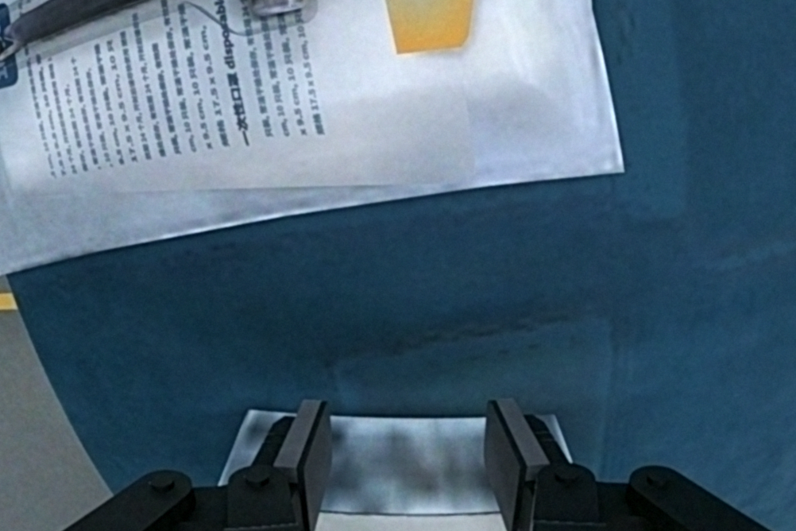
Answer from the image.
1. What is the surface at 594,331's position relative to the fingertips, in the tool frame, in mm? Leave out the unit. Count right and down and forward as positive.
[+68, -17, +40]
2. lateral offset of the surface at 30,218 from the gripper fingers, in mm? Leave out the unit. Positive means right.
-142
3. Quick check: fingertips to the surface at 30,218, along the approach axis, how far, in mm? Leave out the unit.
28
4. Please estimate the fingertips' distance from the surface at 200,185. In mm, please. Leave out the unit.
98
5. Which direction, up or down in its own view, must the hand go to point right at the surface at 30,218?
up
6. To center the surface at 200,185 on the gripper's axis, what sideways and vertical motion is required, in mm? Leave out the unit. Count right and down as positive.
[-65, -69]
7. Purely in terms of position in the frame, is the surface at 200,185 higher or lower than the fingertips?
higher
